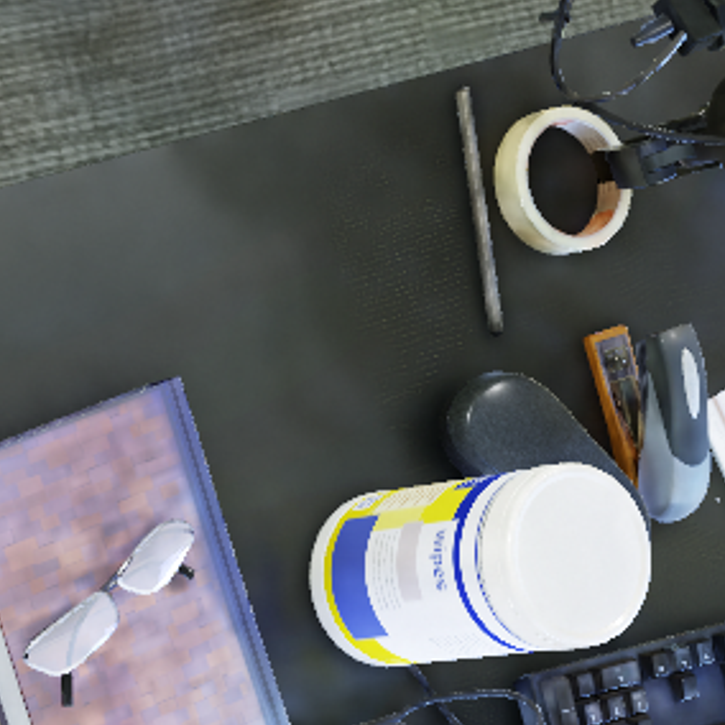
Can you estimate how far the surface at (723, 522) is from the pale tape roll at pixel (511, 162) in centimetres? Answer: Around 29 centimeters.
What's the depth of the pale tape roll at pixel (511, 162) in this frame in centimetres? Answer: Close to 276 centimeters.
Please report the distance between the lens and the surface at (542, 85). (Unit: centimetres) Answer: About 281 centimeters.
